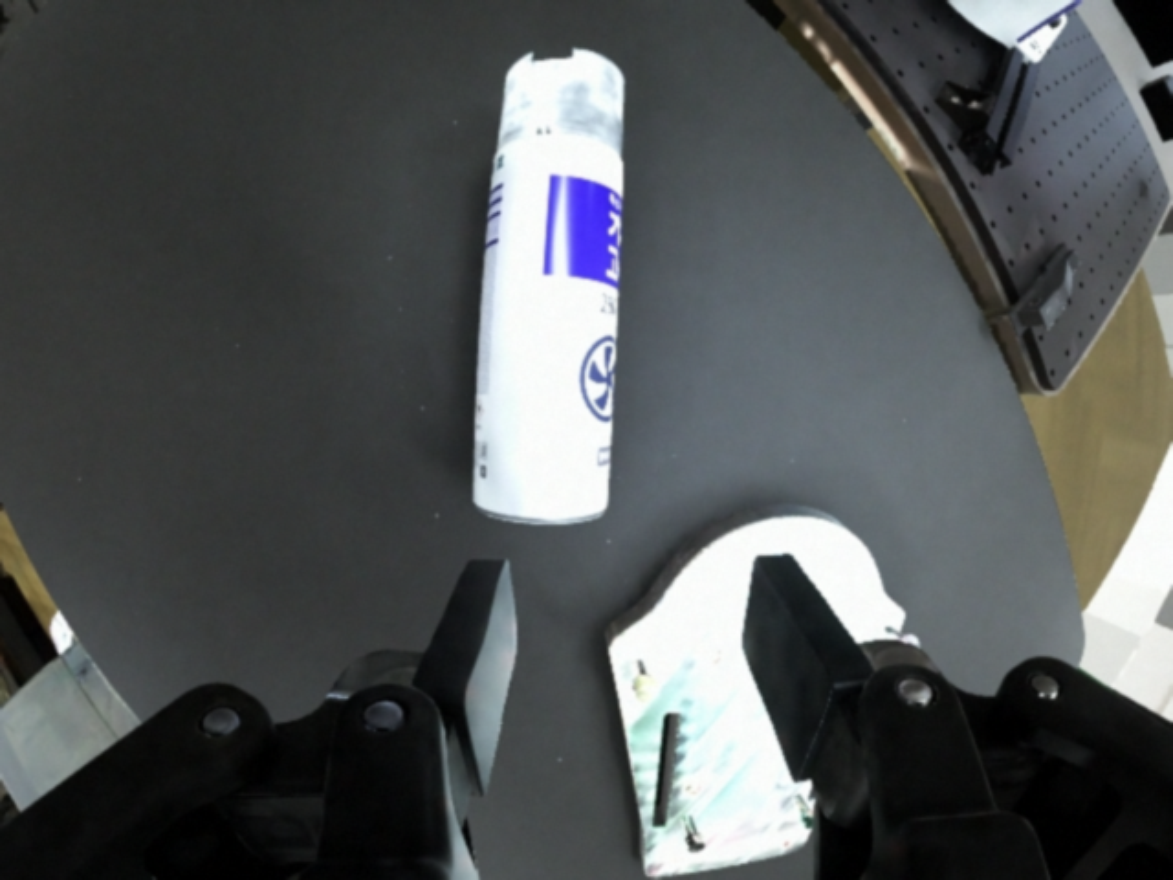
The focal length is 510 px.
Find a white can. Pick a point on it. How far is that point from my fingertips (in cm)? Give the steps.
Where the fingertips would meet: pixel (628, 596), depth ≈ 9.4 cm
White can: pixel (537, 222), depth ≈ 18.9 cm
Forward = object depth - fingertip depth = 18.9 - 9.4 = 9.5 cm
Right of the fingertips ≈ -2.7 cm
Down from the fingertips ≈ -11.5 cm
Straight-line distance = sqrt(forward^2 + right^2 + down^2) = sqrt(9.5^2 + (-2.7)^2 + (-11.5)^2) = 15.2 cm
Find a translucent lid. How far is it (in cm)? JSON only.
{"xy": [580, 109], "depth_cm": 18.6}
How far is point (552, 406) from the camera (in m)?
0.196
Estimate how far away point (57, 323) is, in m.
0.220
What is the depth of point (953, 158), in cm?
24.3
